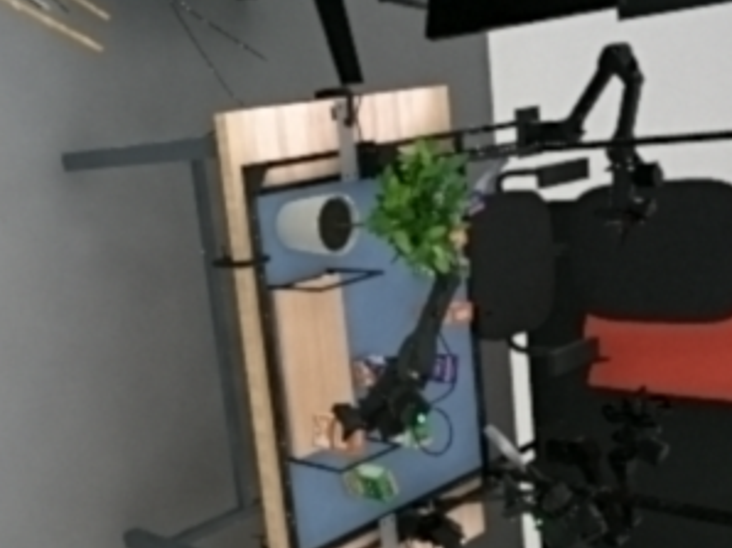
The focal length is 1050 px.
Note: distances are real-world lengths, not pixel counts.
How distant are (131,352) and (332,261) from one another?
2.644ft

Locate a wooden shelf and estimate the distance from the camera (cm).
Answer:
(305, 374), 238.4 cm

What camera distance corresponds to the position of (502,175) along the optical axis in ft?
11.494

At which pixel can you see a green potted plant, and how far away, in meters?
(428,234), 2.102 meters

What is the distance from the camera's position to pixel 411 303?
8.924ft

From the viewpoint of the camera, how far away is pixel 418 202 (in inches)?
84.28

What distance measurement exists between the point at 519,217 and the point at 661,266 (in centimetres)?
46.8

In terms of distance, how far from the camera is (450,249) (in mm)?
2175

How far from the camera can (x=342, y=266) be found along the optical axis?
252.8cm

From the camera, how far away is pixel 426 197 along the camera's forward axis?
2154 mm

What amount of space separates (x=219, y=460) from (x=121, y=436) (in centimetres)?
39.0

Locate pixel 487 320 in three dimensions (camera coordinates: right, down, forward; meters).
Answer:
(0.385, 0.153, 3.429)

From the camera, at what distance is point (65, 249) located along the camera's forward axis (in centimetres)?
280.8

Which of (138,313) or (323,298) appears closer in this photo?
(323,298)

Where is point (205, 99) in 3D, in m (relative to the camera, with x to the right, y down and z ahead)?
(-0.486, -0.525, 3.158)

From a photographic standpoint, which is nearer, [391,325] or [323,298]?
[323,298]

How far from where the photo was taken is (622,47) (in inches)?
110.17

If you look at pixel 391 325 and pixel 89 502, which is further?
pixel 89 502

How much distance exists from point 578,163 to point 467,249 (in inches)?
27.78
